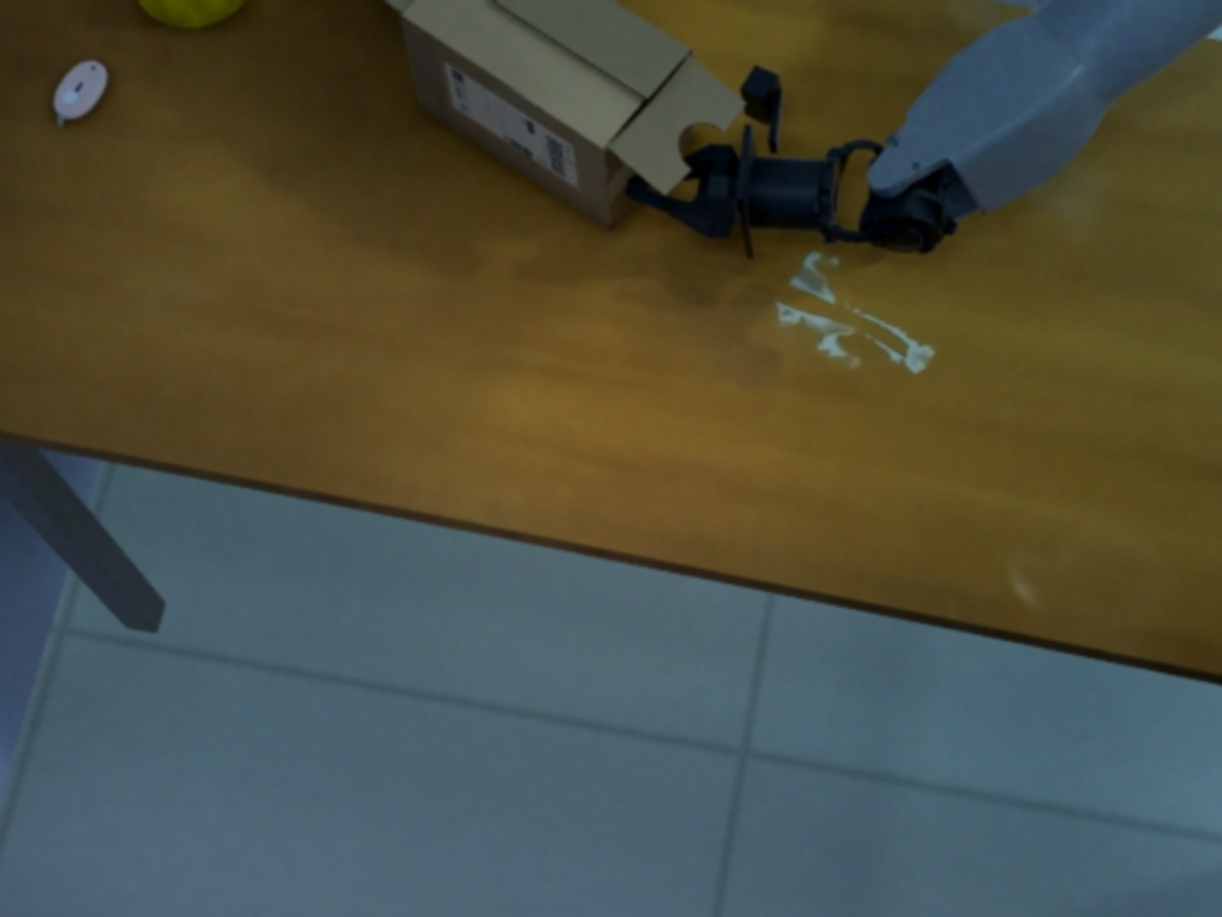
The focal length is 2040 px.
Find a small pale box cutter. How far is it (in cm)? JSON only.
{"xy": [83, 83], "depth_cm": 173.7}
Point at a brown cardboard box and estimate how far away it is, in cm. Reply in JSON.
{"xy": [520, 94], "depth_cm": 157.6}
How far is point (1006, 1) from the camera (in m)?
2.36
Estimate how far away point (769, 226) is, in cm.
160.8
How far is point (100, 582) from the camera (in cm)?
218.4
